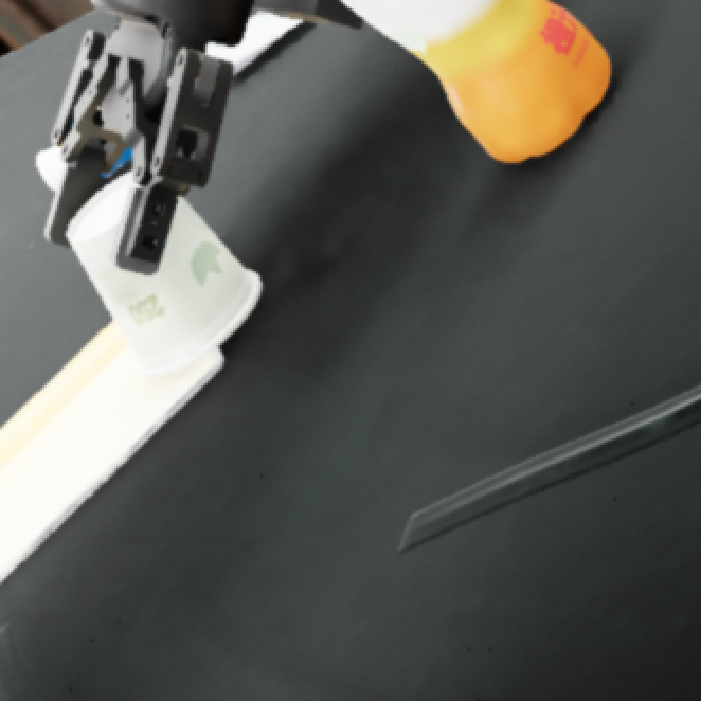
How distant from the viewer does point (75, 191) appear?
1.560 m

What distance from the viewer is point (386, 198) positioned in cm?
150.3

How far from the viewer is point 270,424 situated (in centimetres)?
141.4

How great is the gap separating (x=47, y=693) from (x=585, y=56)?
35.6 cm

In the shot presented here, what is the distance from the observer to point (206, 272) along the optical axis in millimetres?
1517

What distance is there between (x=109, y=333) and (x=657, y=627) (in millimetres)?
625

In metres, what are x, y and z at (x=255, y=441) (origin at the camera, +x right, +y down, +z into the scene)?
(-0.042, 0.040, 1.413)

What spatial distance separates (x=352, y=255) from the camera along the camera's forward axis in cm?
148.3

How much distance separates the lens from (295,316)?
1.482 meters

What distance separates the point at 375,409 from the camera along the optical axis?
4.400ft

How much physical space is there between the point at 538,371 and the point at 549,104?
17.0 cm

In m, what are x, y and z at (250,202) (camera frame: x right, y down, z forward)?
(-0.050, -0.075, 1.638)

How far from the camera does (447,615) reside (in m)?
1.166

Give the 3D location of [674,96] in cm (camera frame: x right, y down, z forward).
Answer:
(13.4, -10.5, 134.2)

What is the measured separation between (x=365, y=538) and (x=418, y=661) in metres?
0.112

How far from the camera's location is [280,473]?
1368 mm

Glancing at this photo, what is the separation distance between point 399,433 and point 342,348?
0.376 ft
